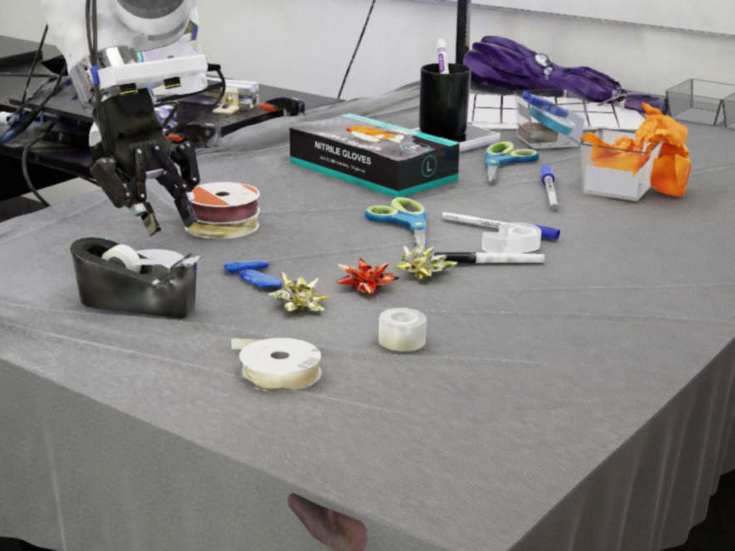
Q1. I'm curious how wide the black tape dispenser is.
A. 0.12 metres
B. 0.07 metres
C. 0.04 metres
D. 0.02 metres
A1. B

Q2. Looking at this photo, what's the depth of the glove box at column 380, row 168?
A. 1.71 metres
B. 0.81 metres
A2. A

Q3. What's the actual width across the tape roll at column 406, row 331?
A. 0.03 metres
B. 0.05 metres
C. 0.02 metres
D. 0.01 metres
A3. B

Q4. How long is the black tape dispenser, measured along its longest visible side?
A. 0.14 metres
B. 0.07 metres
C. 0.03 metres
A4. A

